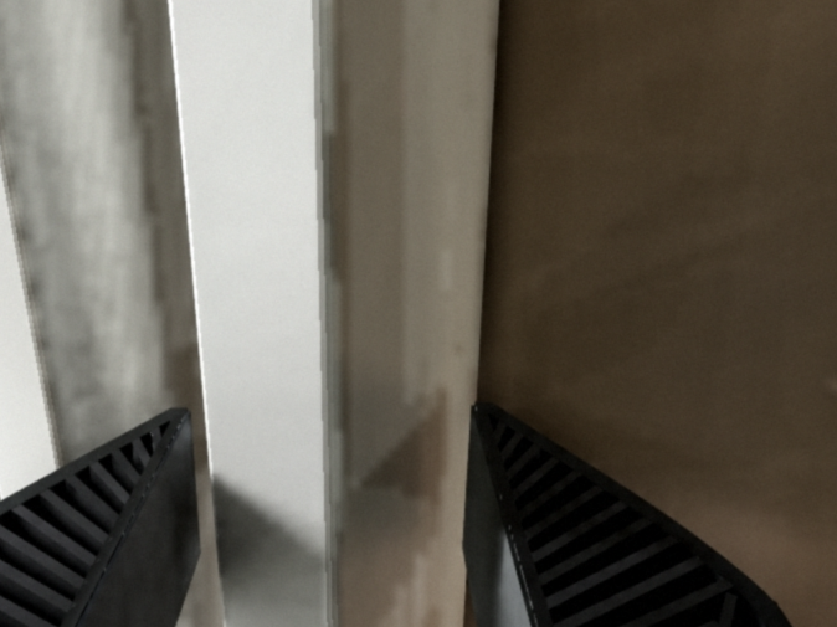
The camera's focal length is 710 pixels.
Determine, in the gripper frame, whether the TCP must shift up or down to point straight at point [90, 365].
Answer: up
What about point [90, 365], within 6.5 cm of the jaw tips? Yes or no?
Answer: yes
